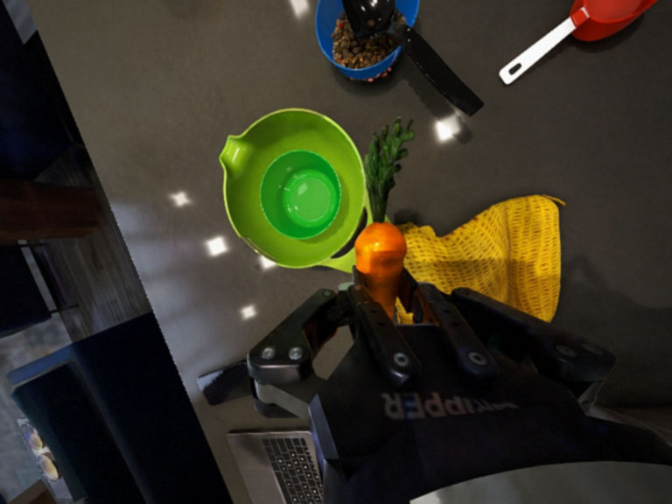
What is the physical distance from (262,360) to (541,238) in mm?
330

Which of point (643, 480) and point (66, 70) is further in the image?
point (66, 70)

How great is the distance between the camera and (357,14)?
9.81 inches

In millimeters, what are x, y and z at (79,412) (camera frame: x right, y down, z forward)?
(-1373, 859, 1072)

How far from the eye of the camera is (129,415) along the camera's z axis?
1144 millimetres

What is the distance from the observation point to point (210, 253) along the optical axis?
39.4 cm

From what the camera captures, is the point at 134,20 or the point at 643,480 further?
the point at 134,20

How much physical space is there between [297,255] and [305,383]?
233 millimetres

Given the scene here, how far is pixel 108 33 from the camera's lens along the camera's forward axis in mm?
371

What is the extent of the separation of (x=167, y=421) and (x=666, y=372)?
79.77 inches

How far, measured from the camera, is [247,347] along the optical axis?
0.409 meters

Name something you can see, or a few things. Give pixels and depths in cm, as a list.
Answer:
- black spoon [404,35]: 22.1 cm
- red measuring cup [596,13]: 21.5 cm
- phone [219,388]: 43.0 cm
- blue bowl [324,13]: 25.2 cm
- carrot [375,241]: 13.6 cm

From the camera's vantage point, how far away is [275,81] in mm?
313

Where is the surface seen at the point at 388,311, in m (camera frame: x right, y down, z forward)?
(0.039, 0.044, 0.150)

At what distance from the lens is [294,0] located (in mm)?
289

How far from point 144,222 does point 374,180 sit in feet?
1.686

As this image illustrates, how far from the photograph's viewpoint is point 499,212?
24.4cm

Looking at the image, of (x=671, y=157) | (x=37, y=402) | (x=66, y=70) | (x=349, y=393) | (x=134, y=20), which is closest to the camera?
(x=349, y=393)
